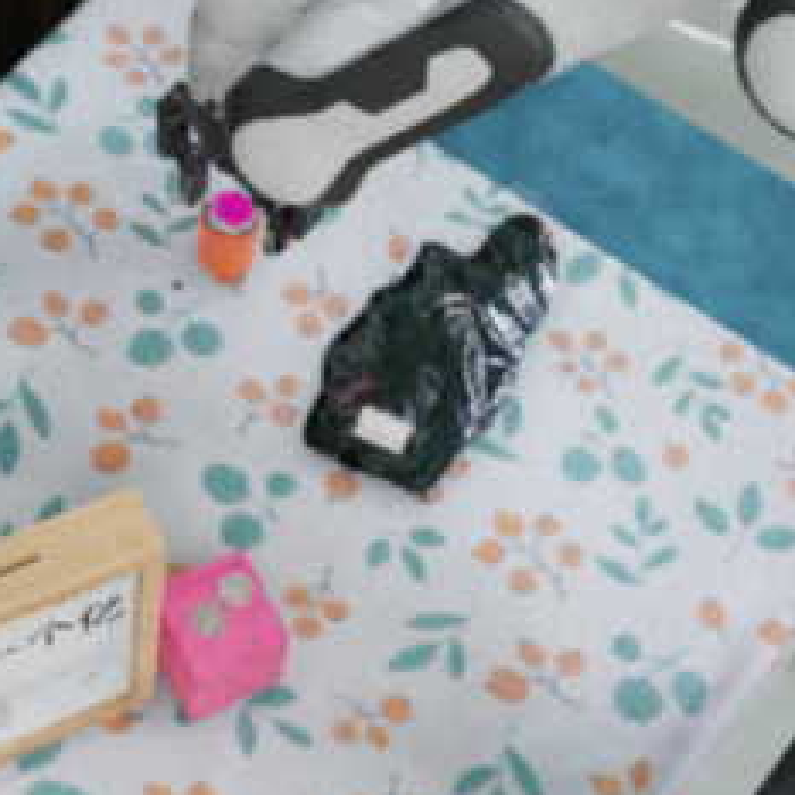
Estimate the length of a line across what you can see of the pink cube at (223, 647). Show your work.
Actual size ~ 9.5 cm
Edge pixels: (186, 573), (247, 695)
Apparent size = sqrt((247 - 186)**2 + (695 - 573)**2) = 136 px
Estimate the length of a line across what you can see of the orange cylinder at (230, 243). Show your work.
Actual size ~ 6.5 cm
Edge pixels: (230, 191), (230, 275)
Apparent size = 275 - 191 = 84 px
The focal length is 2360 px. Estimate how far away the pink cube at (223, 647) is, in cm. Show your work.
Depth = focal length * actual size / apparent size = 2360 * 9.5 / 136 = 164.9 cm
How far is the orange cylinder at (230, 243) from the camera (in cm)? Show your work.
Depth = focal length * actual size / apparent size = 2360 * 6.5 / 84 = 182.6 cm
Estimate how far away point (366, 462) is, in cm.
167.9
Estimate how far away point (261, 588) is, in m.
1.568
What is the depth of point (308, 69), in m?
1.414
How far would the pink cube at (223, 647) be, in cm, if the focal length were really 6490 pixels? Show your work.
Depth = focal length * actual size / apparent size = 6490 * 9.5 / 136 = 453.3 cm
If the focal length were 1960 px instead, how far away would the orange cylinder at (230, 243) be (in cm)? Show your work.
Depth = focal length * actual size / apparent size = 1960 * 6.5 / 84 = 151.7 cm
